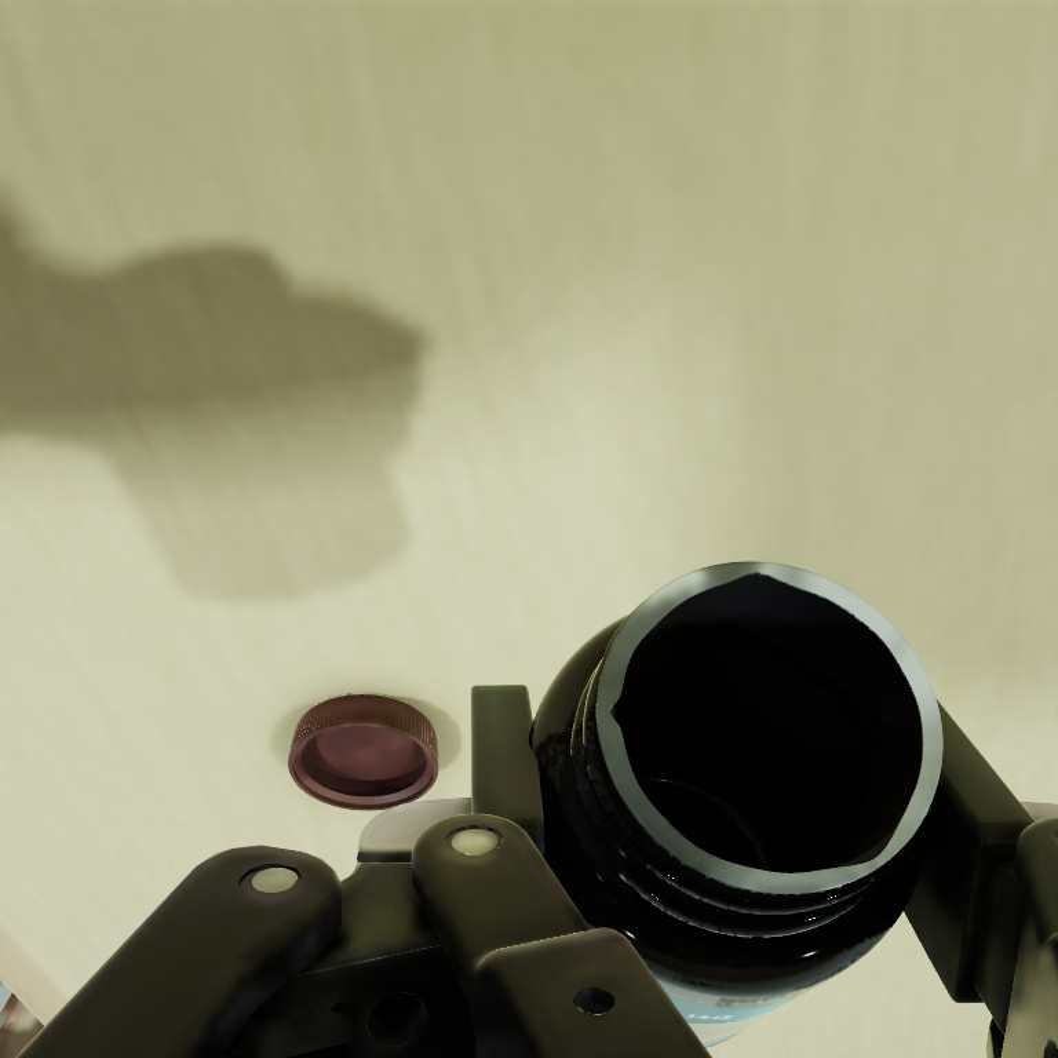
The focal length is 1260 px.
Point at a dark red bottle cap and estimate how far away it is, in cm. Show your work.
Pixel: (351, 745)
Opposite edges: (289, 752), (437, 752)
Size in the image = 437 - 289 = 148 px
Physical size ≈ 4.0 cm
Distance from the camera = focal length · physical size / size in the image = 1260 · 4.0 / 148 = 34.1 cm
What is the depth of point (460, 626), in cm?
32.5
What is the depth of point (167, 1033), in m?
0.09
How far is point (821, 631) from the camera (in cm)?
13.9
